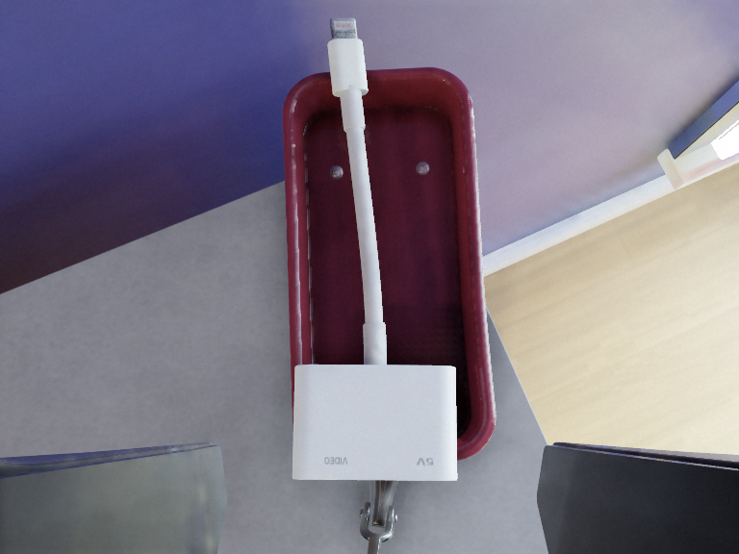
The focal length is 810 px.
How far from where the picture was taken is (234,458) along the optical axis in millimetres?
236

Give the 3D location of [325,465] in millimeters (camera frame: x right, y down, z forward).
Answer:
(-10, 43, 184)

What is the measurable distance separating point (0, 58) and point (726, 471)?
20.1 centimetres

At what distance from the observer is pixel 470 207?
0.203 m

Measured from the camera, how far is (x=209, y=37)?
9.47 inches

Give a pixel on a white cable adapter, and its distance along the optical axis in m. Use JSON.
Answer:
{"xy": [332, 400], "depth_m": 0.187}

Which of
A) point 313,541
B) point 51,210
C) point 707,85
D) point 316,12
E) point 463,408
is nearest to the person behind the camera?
point 463,408

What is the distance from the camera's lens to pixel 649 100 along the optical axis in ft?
1.851

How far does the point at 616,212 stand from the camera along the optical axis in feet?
3.171

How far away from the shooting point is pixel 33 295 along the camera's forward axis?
245 mm

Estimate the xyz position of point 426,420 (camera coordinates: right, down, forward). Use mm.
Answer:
(13, 33, 186)

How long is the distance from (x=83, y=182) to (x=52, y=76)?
77 mm

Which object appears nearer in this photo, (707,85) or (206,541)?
(206,541)

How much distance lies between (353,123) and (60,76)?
8.8cm

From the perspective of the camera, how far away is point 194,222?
9.76 inches

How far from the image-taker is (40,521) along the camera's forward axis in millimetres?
59

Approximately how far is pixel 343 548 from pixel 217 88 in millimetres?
153

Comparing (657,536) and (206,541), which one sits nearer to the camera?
(657,536)
